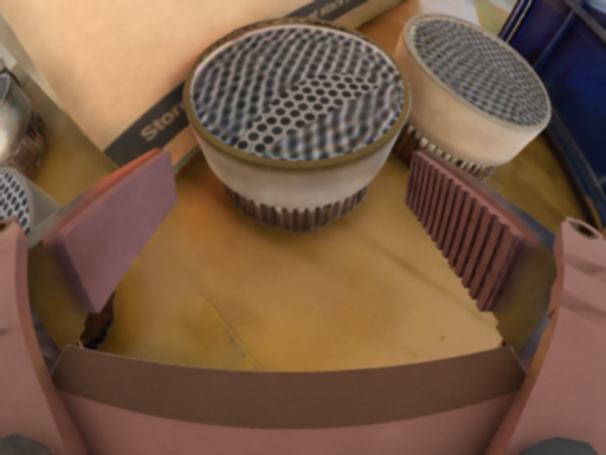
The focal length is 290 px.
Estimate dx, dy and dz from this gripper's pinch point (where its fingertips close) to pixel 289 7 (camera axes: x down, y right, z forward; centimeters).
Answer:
(-8.4, -0.2, 0.9)

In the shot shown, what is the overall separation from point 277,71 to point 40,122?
192mm

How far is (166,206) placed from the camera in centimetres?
8.8

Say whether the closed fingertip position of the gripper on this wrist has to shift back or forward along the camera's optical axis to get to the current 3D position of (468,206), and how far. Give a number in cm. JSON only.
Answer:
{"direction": "back", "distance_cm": 4.8}

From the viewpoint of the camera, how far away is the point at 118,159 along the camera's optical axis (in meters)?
0.101

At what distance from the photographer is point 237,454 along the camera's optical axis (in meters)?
0.015

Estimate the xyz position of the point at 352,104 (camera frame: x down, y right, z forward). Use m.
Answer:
(-0.039, 0.016, 0.088)

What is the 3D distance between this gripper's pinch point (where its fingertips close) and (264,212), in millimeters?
26

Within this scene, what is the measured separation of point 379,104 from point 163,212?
0.256ft

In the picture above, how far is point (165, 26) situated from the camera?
7.6 cm

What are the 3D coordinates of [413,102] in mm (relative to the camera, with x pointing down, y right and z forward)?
(-54, 48, 113)

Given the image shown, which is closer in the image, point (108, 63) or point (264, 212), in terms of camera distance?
point (108, 63)

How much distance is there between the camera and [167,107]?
0.344 ft

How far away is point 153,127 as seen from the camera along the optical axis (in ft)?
0.347

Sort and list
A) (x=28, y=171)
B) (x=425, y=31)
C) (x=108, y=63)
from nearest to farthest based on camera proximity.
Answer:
(x=108, y=63) → (x=425, y=31) → (x=28, y=171)

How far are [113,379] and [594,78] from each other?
0.266 metres

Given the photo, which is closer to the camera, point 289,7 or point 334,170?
point 334,170

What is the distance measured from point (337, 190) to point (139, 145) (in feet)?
0.272

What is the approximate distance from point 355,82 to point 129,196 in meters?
0.080

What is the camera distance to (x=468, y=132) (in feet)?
0.335

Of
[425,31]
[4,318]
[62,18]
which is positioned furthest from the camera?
[425,31]

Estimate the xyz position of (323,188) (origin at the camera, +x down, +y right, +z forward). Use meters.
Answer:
(-0.012, 0.007, 0.092)

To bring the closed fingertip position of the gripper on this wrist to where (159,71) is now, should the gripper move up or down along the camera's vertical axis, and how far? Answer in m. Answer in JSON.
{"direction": "up", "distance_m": 0.033}

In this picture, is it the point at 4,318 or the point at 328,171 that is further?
the point at 328,171

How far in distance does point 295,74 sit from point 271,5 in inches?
2.01

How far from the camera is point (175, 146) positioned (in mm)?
124

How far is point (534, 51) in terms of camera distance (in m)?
0.154
